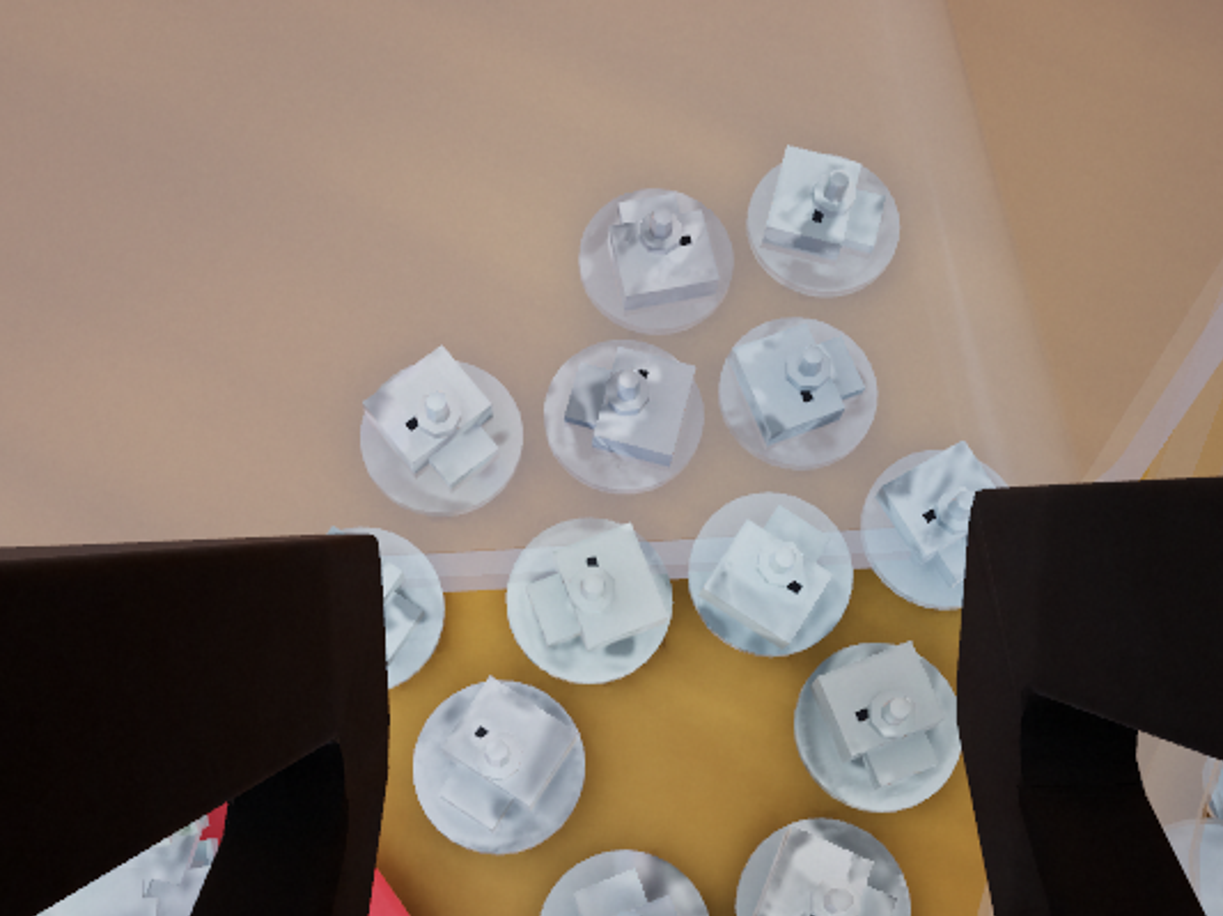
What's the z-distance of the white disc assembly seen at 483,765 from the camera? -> 299 millimetres from the camera.
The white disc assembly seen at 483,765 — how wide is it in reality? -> 33 millimetres wide.
